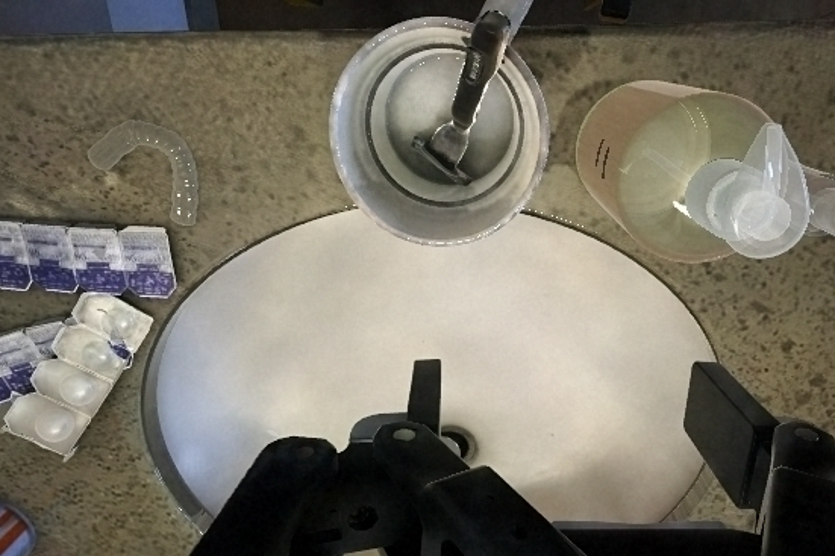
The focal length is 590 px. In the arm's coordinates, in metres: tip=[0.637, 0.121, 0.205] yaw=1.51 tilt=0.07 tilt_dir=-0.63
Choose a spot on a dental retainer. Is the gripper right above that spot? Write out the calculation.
Dental retainer: pixel (103, 147)
Spot straight below the gripper: (518, 211)
Gap right in the image ≈ -0.247 m
Gap up in the image ≈ 0.032 m
Image right, in the arm's axes = (cos(yaw), sin(yaw)) = (cos(1.51), sin(1.51)) = (0.061, 0.998)
Image up, in the arm's axes = (-sin(yaw), cos(yaw)) = (-0.998, 0.061)
Move = gap right * image right + gap up * image up = -0.247 * (0.061, 0.998) + 0.032 * (-0.998, 0.061) = (-0.047, -0.245) m
New position = tip + move = (0.637, 0.121) + (-0.047, -0.245) = (0.590, -0.124) m
Distance to move = sqrt((-0.047)^2 + (-0.245)^2) = 0.249 m
Lined up (within 0.02 m)? 0.249 >= 0.02, so no
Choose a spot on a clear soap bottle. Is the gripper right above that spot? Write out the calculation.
Clear soap bottle: pixel (662, 138)
Spot straight below the gripper: (518, 211)
Gap right in the image ≈ 0.046 m
Gap up in the image ≈ 0.060 m
Image right, in the arm's axes = (cos(yaw), sin(yaw)) = (cos(1.51), sin(1.51)) = (0.061, 0.998)
Image up, in the arm's axes = (-sin(yaw), cos(yaw)) = (-0.998, 0.061)
Move = gap right * image right + gap up * image up = 0.046 * (0.061, 0.998) + 0.060 * (-0.998, 0.061) = (-0.057, 0.050) m
New position = tip + move = (0.637, 0.121) + (-0.057, 0.050) = (0.580, 0.171) m
Distance to move = sqrt((-0.057)^2 + 0.050^2) = 0.076 m
Lined up (within 0.02 m)? 0.076 >= 0.02, so no
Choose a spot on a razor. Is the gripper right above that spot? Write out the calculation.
Razor: pixel (447, 155)
Spot straight below the gripper: (518, 211)
Gap right in the image ≈ -0.042 m
Gap up in the image ≈ 0.039 m
Image right, in the arm's axes = (cos(yaw), sin(yaw)) = (cos(1.51), sin(1.51)) = (0.061, 0.998)
Image up, in the arm's axes = (-sin(yaw), cos(yaw)) = (-0.998, 0.061)
Move = gap right * image right + gap up * image up = -0.042 * (0.061, 0.998) + 0.039 * (-0.998, 0.061) = (-0.041, -0.040) m
New position = tip + move = (0.637, 0.121) + (-0.041, -0.040) = (0.596, 0.081) m
Distance to move = sqrt((-0.041)^2 + (-0.040)^2) = 0.057 m
Lined up (within 0.02 m)? 0.057 >= 0.02, so no
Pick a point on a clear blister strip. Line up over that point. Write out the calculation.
Clear blister strip: pixel (78, 368)
Spot straight below the gripper: (518, 211)
Gap right in the image ≈ -0.292 m
Gap up in the image ≈ -0.115 m
Image right, in the arm's axes = (cos(yaw), sin(yaw)) = (cos(1.51), sin(1.51)) = (0.061, 0.998)
Image up, in the arm's axes = (-sin(yaw), cos(yaw)) = (-0.998, 0.061)
Move = gap right * image right + gap up * image up = -0.292 * (0.061, 0.998) + (-0.115) * (-0.998, 0.061) = (0.097, -0.298) m
New position = tip + move = (0.637, 0.121) + (0.097, -0.298) = (0.734, -0.177) m
Distance to move = sqrt(0.097^2 + (-0.298)^2) = 0.313 m
Lined up already (within 0.02 m)? 0.313 >= 0.02, so no
